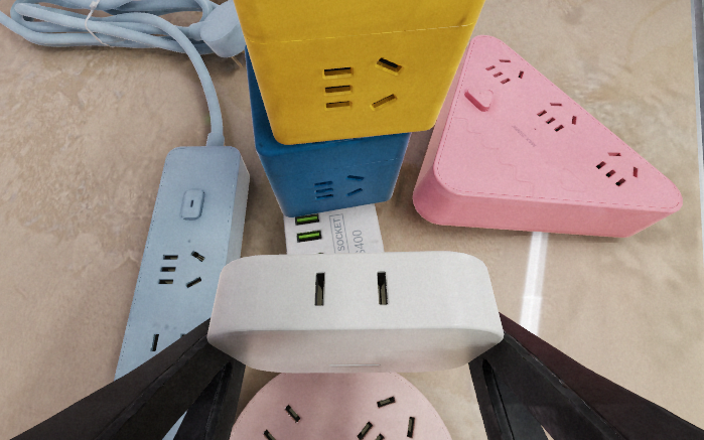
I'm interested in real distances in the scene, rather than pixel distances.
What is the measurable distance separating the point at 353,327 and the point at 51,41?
33.4cm

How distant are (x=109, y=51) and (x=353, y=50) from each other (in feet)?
0.910

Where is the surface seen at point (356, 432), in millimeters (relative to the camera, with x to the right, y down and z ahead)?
(1, 89, 137)

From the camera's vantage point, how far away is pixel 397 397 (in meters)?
0.142

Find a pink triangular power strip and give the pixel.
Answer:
(494, 157)

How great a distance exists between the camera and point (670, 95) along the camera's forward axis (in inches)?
9.66

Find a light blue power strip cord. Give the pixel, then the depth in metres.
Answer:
(151, 20), 0.236 metres

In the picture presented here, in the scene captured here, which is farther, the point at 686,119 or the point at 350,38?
the point at 686,119

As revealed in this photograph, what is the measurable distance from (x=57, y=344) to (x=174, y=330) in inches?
3.30

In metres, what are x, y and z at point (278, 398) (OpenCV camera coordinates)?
(-0.032, 0.078, 0.141)

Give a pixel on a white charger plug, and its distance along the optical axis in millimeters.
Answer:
(324, 299), 65 millimeters

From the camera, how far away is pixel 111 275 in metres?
0.191

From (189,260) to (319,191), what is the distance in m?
0.077

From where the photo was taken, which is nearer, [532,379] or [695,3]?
[532,379]

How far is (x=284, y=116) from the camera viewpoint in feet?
0.339

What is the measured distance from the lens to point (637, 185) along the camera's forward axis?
0.586ft

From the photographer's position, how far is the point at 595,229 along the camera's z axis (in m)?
0.187

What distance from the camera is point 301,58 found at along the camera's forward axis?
85mm

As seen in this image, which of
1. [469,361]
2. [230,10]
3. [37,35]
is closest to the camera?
[469,361]

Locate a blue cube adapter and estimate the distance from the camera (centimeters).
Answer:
(303,166), 12.9 centimeters

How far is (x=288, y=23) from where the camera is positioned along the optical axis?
0.076 m
